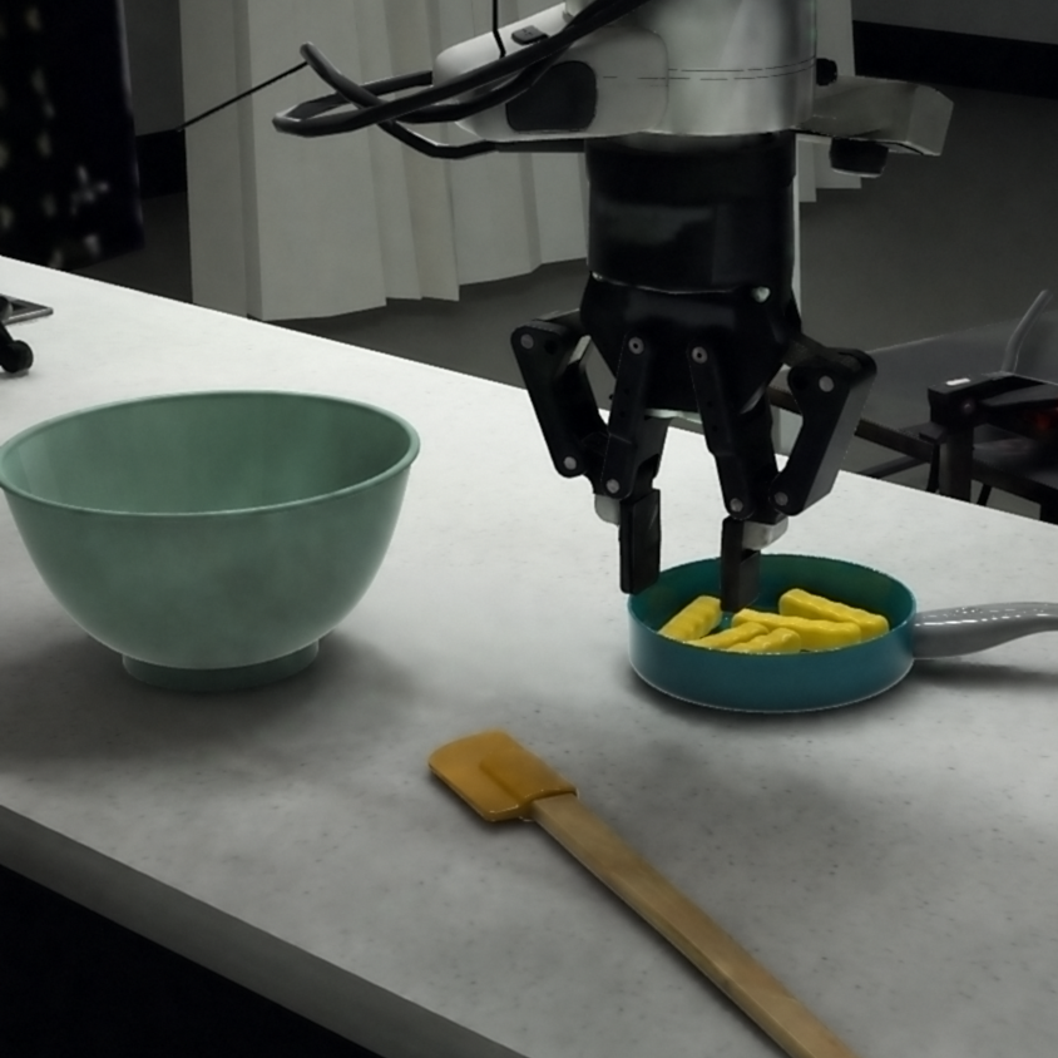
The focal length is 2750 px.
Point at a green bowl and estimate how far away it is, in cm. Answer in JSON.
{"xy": [184, 538], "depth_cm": 100.9}
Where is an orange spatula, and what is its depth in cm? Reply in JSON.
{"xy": [485, 765], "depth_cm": 98.3}
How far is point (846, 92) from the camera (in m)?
0.989
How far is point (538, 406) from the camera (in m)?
1.011
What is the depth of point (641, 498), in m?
1.014
